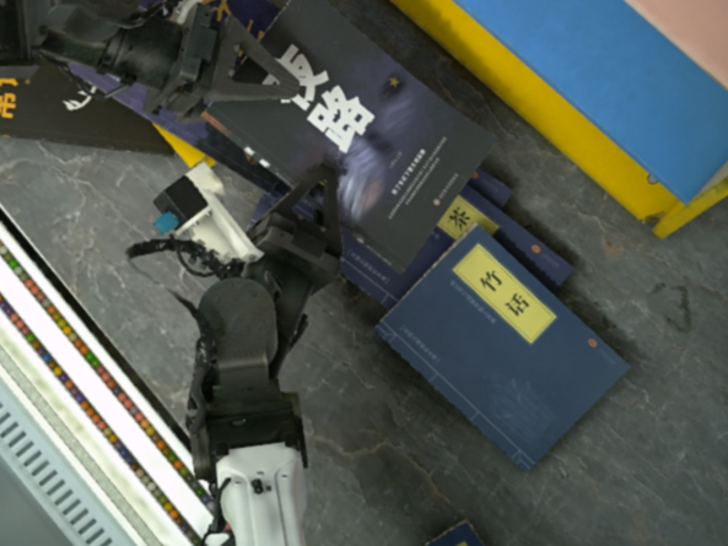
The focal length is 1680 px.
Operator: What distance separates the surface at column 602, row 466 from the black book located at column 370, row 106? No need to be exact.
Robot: about 0.4 meters
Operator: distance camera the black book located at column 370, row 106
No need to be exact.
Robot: about 1.4 meters
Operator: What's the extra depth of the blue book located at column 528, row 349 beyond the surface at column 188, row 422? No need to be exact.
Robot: about 0.2 meters
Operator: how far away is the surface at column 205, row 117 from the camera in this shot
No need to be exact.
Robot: about 1.4 meters
